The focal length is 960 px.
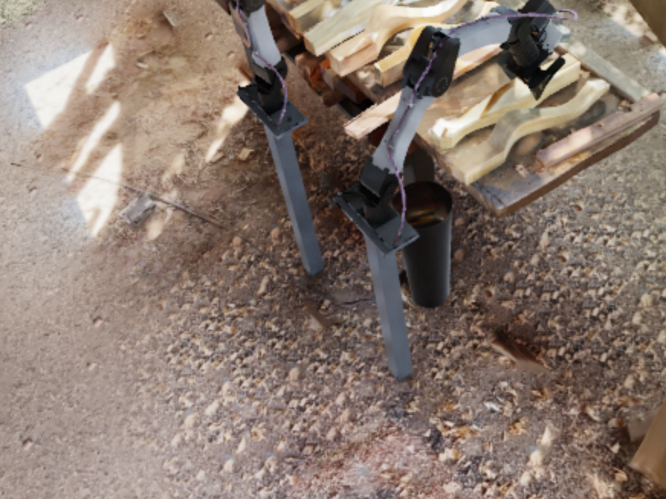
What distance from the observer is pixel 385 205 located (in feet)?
7.426

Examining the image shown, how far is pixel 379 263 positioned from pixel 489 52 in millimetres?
644

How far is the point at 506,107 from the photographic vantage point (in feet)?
7.998

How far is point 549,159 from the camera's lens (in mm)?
2365

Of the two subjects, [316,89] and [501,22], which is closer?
[501,22]

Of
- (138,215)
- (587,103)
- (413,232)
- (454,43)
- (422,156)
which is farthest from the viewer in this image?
(138,215)

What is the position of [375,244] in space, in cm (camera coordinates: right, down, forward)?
(9.9, -1.1, 229.7)

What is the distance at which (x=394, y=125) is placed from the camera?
218.6 centimetres

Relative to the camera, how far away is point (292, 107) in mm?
2593

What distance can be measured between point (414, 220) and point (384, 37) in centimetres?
51.1

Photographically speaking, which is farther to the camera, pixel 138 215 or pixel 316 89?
pixel 138 215

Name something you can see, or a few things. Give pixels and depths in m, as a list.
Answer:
- light wood curved leg (514, 128): 2.377 m
- large leg blank (367, 51): 2.653 m
- reddish wooden plank (353, 130): 2.518 m

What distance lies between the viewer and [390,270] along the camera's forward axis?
2496mm

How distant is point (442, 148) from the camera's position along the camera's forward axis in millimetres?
2456

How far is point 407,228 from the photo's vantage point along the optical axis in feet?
7.531

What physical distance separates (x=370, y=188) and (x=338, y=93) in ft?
2.475

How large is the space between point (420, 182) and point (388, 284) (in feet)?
1.391

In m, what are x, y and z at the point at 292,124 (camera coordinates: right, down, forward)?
(-0.108, -0.332, 2.563)
